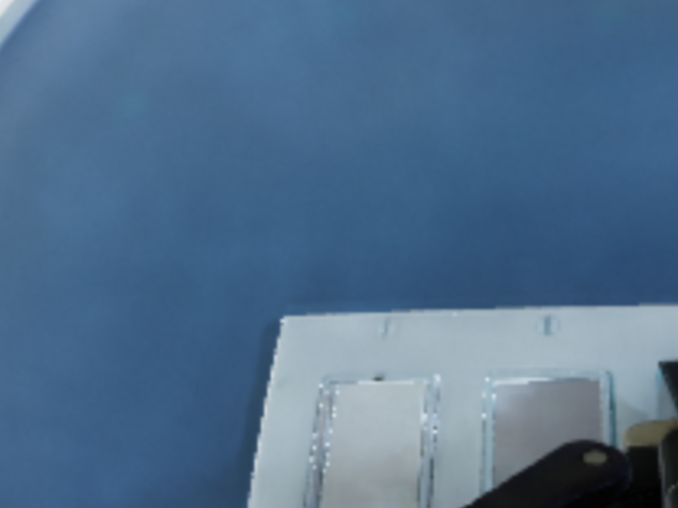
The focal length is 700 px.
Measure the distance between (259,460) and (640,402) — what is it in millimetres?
103

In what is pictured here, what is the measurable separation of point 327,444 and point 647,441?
0.09 meters

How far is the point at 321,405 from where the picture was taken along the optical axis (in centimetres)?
18.8

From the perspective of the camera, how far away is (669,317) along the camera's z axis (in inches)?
6.84

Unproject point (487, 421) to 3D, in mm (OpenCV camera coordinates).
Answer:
(37, 43, 170)

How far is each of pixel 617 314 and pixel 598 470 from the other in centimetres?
8.7

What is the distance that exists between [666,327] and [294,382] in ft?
0.34

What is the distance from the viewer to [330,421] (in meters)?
0.18

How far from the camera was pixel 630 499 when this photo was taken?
10.1 cm

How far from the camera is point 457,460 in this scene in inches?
6.57

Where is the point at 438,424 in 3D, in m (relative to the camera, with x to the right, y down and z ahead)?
(0.025, 0.044, 0.175)

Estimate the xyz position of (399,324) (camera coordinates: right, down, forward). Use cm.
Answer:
(1.7, 2.0, 19.8)

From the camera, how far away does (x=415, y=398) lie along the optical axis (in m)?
0.18

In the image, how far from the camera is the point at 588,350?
17.5 centimetres

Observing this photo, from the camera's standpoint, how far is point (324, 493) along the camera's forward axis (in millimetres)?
170

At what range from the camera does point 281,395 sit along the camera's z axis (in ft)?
0.64
